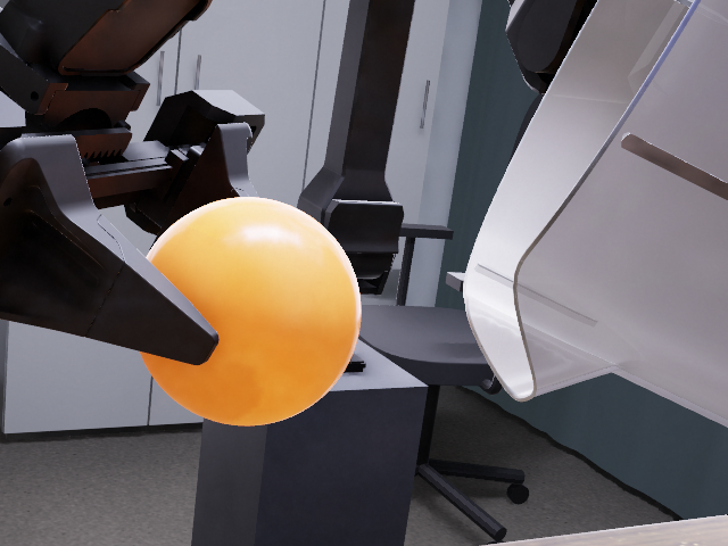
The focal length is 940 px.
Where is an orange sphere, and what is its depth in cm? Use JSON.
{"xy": [262, 321], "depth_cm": 27.4}
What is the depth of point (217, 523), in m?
0.816
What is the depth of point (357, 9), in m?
0.699
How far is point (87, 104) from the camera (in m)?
0.321
